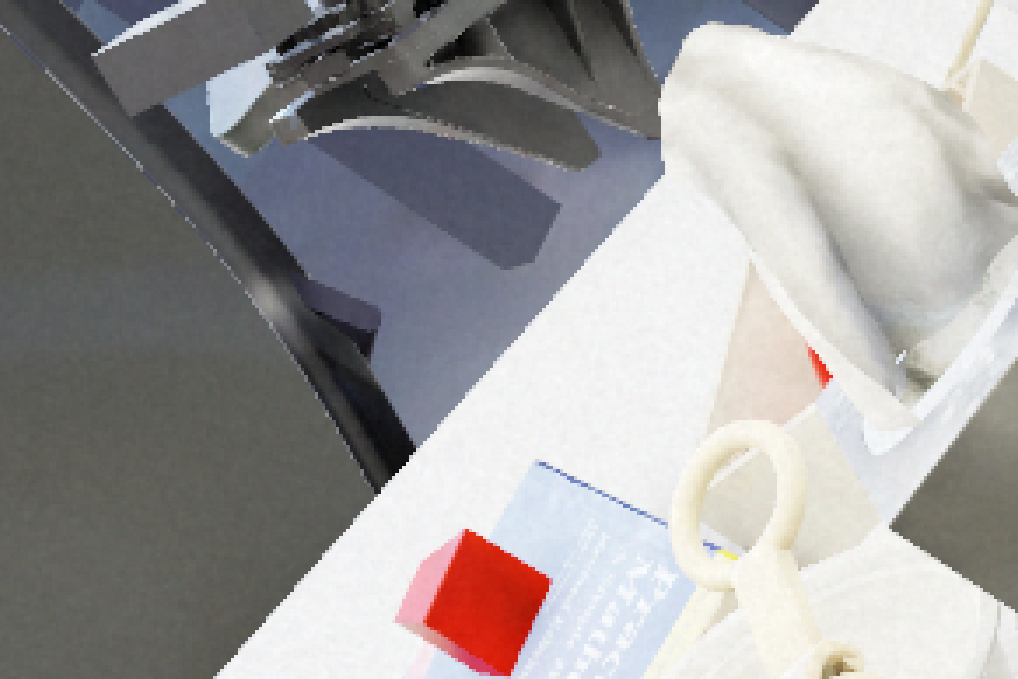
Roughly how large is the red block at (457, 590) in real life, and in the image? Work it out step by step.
True size ≈ 4.6 cm
Edge pixels: (418, 567), (528, 633)
Size in the image = √((528 − 418)² + (633 − 567)²) = 128 px
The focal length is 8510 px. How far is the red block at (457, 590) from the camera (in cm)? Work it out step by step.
Depth = focal length × true size / size in the image = 8510 × 4.6 / 128 = 305.8 cm
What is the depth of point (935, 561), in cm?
268.7
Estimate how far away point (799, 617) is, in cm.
226.7
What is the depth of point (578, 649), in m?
2.950
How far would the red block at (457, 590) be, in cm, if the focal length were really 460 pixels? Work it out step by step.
Depth = focal length × true size / size in the image = 460 × 4.6 / 128 = 16.5 cm
